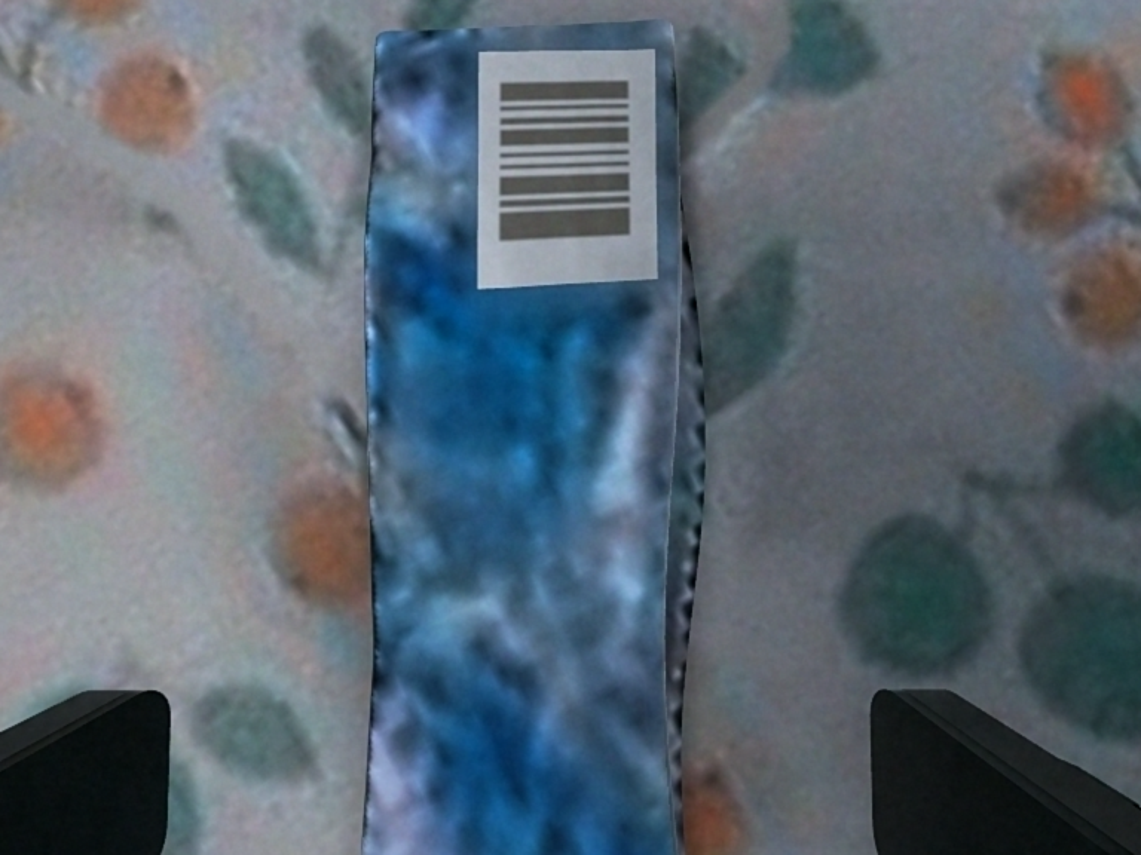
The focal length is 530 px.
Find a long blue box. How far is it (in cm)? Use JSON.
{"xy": [483, 334], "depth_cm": 8.3}
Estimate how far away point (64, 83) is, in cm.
10.6
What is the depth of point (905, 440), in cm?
10.3
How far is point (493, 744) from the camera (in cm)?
8.0
